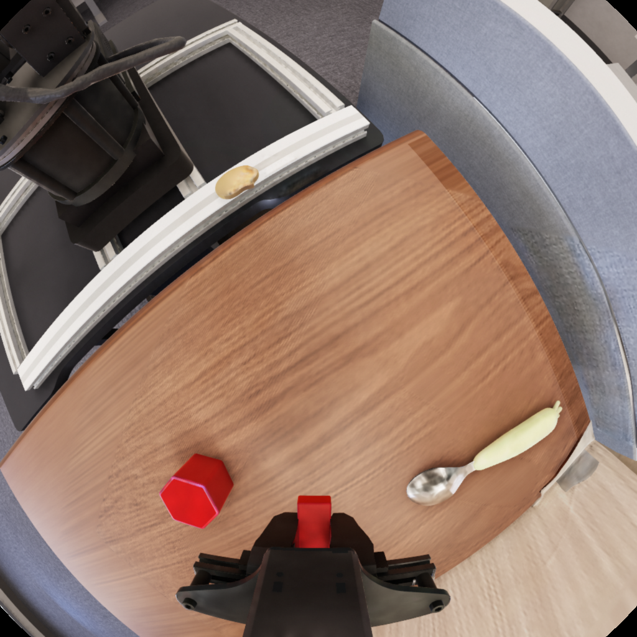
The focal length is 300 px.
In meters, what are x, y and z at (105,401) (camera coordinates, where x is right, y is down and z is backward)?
(-0.169, 0.066, -0.186)

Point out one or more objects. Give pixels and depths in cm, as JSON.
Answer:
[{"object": "spoon", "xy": [517, 438], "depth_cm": 17.8}, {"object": "red hexagonal prism", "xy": [191, 484], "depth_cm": 14.6}]

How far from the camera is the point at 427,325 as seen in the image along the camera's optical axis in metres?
0.194

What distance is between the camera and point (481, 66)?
0.571ft

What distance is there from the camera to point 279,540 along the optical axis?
0.335ft

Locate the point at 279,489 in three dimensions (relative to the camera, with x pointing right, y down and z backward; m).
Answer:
(-0.028, 0.122, -0.186)

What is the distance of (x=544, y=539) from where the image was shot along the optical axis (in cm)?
14.6

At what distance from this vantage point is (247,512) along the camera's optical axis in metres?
0.185

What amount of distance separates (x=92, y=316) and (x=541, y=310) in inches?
14.44

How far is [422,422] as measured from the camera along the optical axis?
191 millimetres

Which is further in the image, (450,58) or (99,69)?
(450,58)

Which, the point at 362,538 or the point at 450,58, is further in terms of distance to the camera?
the point at 450,58

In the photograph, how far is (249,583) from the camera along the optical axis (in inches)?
2.63

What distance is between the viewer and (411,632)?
13.8 centimetres

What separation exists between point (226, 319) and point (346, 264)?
8.8cm

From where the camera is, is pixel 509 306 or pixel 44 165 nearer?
pixel 44 165

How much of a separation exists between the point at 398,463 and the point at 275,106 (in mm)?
313

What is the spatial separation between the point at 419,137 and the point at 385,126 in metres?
0.207
